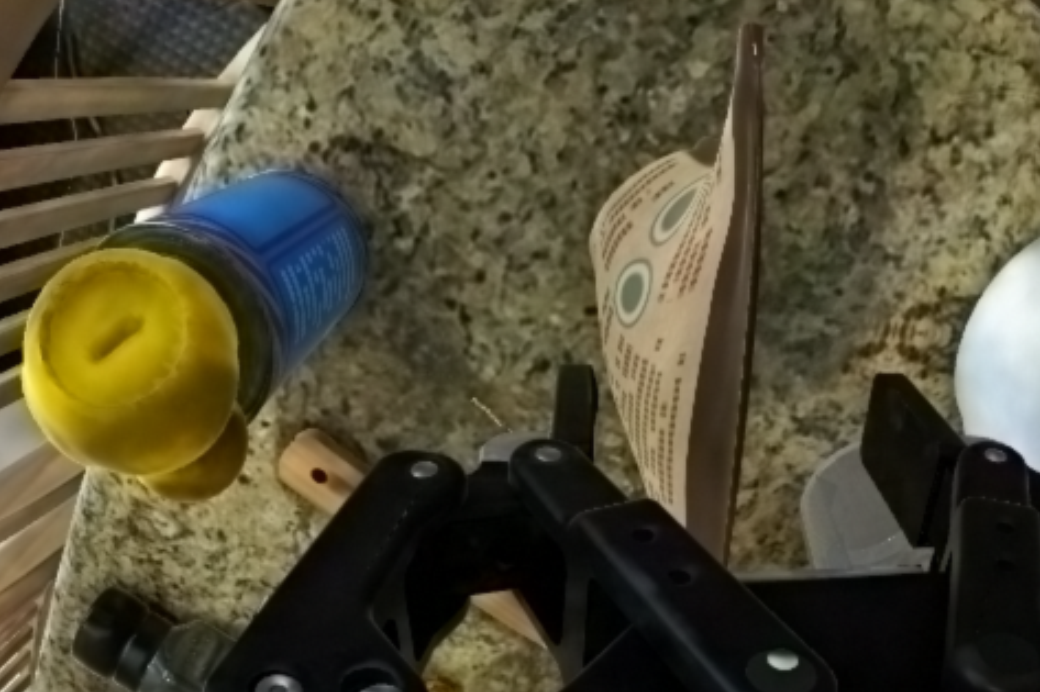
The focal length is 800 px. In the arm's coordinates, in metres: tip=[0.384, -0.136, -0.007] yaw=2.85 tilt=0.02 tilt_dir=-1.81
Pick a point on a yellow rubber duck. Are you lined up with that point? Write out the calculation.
Yellow rubber duck: at (163, 337)
Going straight down, the gripper lands at: (720, 379)
Gap right in the picture ≈ -0.138 m
Gap up in the picture ≈ 0.004 m
Picture right, in the arm's axes = (cos(yaw), sin(yaw)) = (cos(2.85), sin(2.85)) = (-0.958, 0.287)
Picture up, in the arm's axes = (-sin(yaw), cos(yaw)) = (-0.287, -0.958)
Move = gap right · picture right + gap up · picture up = -0.138 · (-0.958, 0.287) + 0.004 · (-0.287, -0.958) = (0.131, -0.043) m
Goal = tip + move = (0.384, -0.136) + (0.131, -0.043) = (0.515, -0.179) m
Distance to move = √(0.131² + (-0.043)²) = 0.138 m
Lined up (within 0.02 m)? 0.138 ≥ 0.02, so no
